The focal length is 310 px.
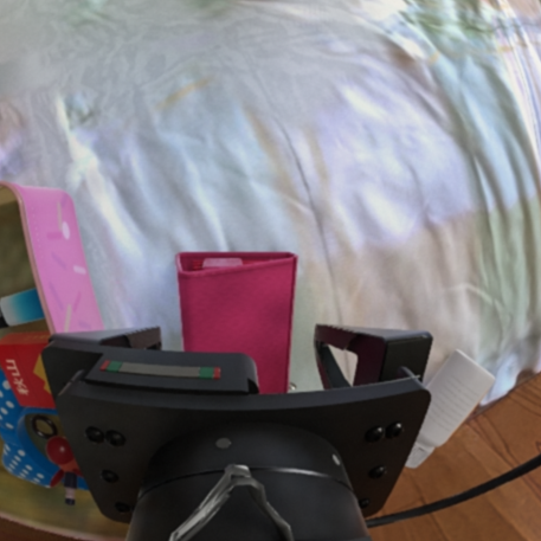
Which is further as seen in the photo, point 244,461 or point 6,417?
point 6,417

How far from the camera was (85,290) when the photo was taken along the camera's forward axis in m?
0.165

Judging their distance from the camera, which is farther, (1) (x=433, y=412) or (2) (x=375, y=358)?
(1) (x=433, y=412)

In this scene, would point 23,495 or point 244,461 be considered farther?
point 23,495

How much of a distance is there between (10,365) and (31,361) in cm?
2.4

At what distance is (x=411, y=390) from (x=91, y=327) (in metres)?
0.172

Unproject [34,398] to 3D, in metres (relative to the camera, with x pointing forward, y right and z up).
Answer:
(0.166, -0.168, -0.101)

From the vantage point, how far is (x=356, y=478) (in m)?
0.080

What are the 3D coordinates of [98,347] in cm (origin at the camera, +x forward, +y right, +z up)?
(8.4, -5.3, -2.6)

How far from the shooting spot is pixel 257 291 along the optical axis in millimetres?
161

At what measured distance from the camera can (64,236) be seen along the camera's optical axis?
145mm

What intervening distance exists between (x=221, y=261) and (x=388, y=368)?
0.336 ft

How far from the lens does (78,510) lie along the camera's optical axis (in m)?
0.193

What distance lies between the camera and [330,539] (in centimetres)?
4.0

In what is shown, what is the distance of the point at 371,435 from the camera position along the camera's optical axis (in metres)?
0.072

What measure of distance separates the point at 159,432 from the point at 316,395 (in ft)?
0.132

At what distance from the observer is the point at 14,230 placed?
156 millimetres

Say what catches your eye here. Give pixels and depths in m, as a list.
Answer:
- white pill bottle [470, 380]: 0.194 m
- blue gradient stick [2, 317]: 0.160 m
